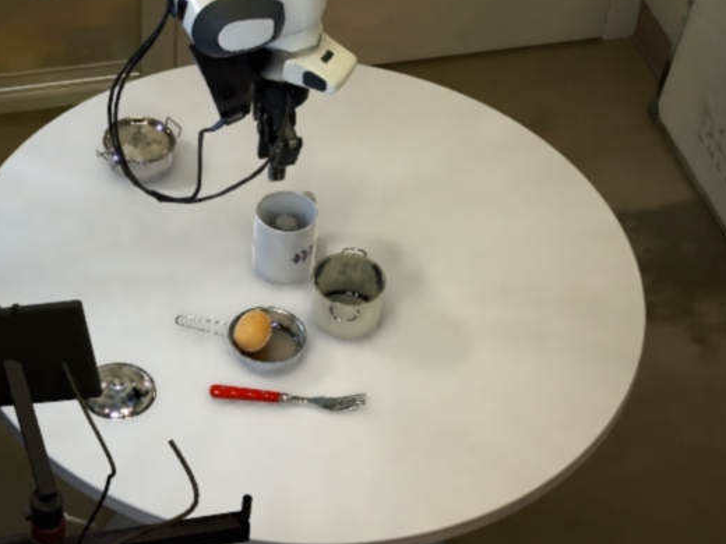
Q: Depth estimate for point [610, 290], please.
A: 2.69m.
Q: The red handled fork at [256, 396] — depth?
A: 2.49m.
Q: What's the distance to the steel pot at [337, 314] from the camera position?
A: 2.55m.
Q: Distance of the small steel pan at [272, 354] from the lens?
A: 2.55m.
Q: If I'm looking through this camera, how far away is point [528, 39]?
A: 4.25m.
